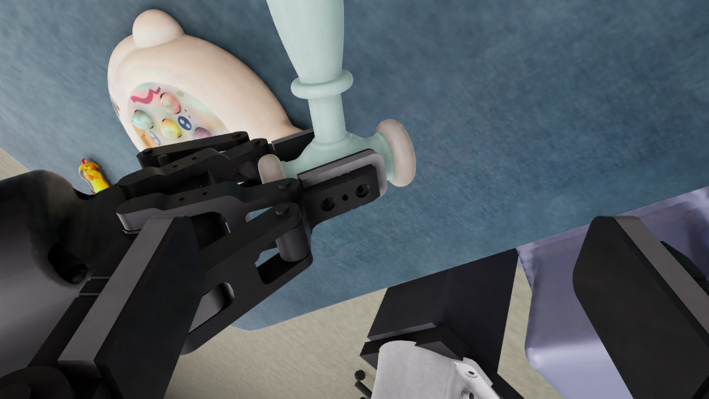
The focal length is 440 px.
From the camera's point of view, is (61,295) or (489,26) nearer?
(61,295)

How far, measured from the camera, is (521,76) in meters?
0.331

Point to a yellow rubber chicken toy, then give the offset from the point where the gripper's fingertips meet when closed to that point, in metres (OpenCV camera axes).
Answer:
(88, 171), offset (-0.394, -0.048, 0.541)

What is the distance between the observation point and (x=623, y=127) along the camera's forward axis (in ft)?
1.072

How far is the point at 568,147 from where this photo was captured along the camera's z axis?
354mm

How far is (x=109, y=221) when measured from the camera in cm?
17.8

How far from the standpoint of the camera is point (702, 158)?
1.049ft

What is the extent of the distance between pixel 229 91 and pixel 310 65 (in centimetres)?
25.2

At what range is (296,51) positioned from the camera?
0.175 meters

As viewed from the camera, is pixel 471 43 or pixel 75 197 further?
pixel 471 43

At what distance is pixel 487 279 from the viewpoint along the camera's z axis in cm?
71.3

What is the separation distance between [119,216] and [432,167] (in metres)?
0.304

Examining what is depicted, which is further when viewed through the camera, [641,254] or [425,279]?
[425,279]

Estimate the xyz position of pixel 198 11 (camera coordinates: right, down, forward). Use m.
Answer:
(-0.143, -0.172, 0.406)

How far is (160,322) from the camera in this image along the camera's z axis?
0.079m

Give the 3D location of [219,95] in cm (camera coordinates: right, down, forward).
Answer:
(-12.4, -9.5, 40.5)

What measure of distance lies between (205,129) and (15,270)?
309 mm

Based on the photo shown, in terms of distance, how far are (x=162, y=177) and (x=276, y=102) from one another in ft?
0.846
